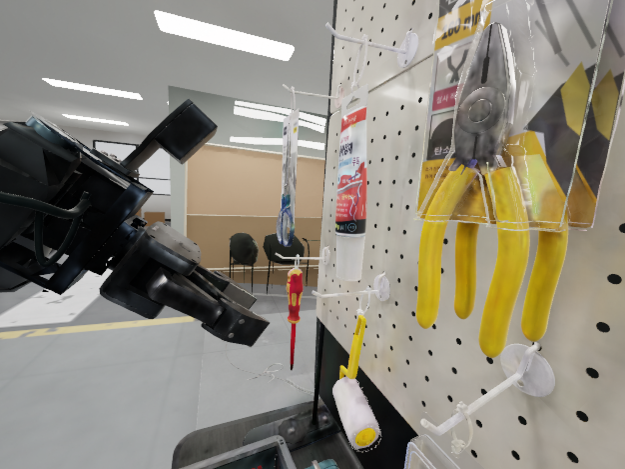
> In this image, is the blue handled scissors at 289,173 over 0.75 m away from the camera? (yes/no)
No
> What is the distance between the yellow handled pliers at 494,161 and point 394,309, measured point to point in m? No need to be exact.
Somewhere around 0.24 m.
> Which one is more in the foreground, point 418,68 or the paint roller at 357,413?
Point 418,68 is closer.
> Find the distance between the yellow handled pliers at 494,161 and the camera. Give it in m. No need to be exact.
The camera is 0.12 m from the yellow handled pliers at 494,161.
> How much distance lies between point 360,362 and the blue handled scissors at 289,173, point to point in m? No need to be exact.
Approximately 0.31 m.
